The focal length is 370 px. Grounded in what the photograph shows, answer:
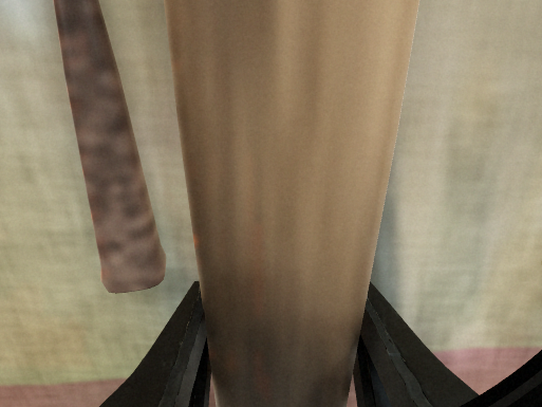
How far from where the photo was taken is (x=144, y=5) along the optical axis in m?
0.08

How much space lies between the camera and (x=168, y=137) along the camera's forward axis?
0.305ft

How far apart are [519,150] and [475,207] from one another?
0.02m

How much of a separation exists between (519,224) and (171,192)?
99 millimetres

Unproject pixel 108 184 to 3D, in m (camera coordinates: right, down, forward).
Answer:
(-0.039, -0.005, 0.087)

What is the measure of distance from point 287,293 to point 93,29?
0.228 feet

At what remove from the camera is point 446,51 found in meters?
0.08

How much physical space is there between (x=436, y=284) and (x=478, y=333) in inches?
1.07

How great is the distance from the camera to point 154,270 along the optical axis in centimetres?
9.9

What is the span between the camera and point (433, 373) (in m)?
0.07

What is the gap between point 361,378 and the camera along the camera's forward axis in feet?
0.33

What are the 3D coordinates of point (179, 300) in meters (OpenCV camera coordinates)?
(-0.030, 0.031, 0.119)

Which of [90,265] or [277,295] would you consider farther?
[90,265]

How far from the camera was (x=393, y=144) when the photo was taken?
67 mm

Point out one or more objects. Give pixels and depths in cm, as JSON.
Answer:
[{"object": "brown tapered stick", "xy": [99, 143], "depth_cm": 8.3}]

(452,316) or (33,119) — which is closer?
(33,119)

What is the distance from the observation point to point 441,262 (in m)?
0.11

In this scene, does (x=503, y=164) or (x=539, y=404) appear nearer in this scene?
(x=539, y=404)
